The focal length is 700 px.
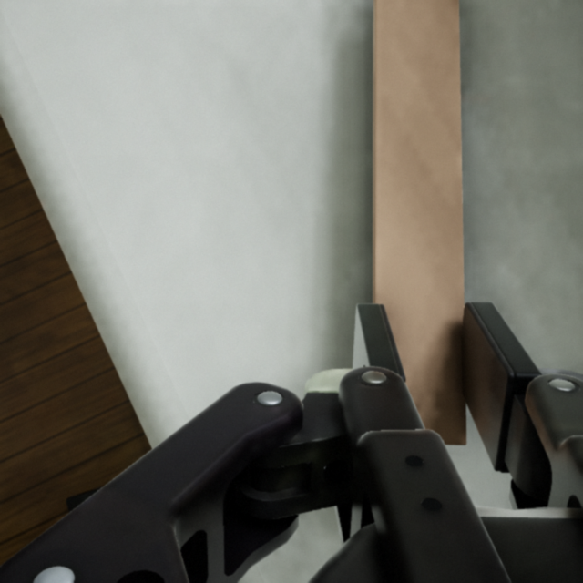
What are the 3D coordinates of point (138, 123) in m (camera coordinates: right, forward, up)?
(-0.044, 0.201, 0.048)

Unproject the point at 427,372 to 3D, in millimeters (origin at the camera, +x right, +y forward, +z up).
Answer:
(33, 169, -19)

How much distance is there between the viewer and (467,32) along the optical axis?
206 mm

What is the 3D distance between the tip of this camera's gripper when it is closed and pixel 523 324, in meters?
0.043

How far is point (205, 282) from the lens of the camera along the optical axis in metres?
0.196

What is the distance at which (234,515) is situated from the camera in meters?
0.126

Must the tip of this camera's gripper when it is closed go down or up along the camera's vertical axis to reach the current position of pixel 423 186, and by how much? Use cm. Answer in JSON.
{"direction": "up", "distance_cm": 3.9}

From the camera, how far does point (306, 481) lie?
12.3 cm

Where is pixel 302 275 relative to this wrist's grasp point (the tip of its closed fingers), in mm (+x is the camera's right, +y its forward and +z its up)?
(-28, 27, 17)

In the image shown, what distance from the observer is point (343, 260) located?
198mm

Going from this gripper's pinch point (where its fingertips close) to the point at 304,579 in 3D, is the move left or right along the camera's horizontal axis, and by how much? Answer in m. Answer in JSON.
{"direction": "left", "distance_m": 0.028}

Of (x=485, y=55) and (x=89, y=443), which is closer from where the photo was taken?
(x=485, y=55)

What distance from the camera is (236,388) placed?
12.2 centimetres

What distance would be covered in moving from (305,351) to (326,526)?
0.156ft

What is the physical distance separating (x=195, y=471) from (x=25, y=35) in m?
0.157

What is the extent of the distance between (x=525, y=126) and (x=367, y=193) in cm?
5.0

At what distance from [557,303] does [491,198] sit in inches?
1.38

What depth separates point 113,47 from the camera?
204 mm

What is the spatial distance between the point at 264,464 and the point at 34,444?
41.53 inches

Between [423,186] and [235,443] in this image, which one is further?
[423,186]

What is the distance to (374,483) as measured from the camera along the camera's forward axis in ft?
0.304

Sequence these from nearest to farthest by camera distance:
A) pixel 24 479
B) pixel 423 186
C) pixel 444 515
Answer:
pixel 444 515
pixel 423 186
pixel 24 479

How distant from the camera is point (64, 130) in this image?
0.658ft

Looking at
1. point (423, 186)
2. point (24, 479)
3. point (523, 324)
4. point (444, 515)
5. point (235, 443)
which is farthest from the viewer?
point (24, 479)

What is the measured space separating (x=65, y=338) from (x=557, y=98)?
998 mm

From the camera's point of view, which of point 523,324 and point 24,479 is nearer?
point 523,324

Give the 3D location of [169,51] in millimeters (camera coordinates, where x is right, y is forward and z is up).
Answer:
(-35, 204, 70)
